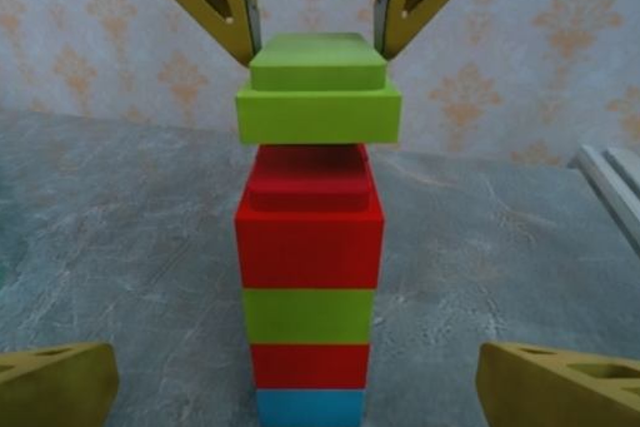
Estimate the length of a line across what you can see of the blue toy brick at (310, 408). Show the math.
Real size ≈ 3.1 cm
Endpoints: (257, 408), (362, 409)
Size in the image = sqrt((362 - 257)^2 + (409 - 408)^2) = 105 px
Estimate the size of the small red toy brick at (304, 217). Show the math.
Real size ≈ 3.1 cm
Endpoints: (235, 217), (383, 217)
Size in the image = 383 - 235 = 148 px
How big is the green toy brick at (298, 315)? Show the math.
Real size ≈ 3.1 cm
Endpoints: (243, 313), (371, 318)
Size in the image = sqrt((371 - 243)^2 + (318 - 313)^2) = 128 px
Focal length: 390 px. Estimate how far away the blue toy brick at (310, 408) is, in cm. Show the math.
Distance from the camera = focal length * real size / size in the image = 390 * 3.1 / 105 = 11.5 cm
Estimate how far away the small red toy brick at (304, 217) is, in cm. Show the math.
Distance from the camera = focal length * real size / size in the image = 390 * 3.1 / 148 = 8.2 cm
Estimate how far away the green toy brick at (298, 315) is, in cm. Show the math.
Distance from the camera = focal length * real size / size in the image = 390 * 3.1 / 128 = 9.4 cm
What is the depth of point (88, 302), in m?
0.170
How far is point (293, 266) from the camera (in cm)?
8.8
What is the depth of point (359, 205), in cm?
8.2
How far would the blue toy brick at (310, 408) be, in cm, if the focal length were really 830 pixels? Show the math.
Distance from the camera = focal length * real size / size in the image = 830 * 3.1 / 105 = 24.5 cm
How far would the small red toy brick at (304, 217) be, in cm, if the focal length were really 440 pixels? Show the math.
Distance from the camera = focal length * real size / size in the image = 440 * 3.1 / 148 = 9.2 cm
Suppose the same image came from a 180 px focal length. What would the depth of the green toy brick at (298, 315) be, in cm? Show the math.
Distance from the camera = focal length * real size / size in the image = 180 * 3.1 / 128 = 4.4 cm
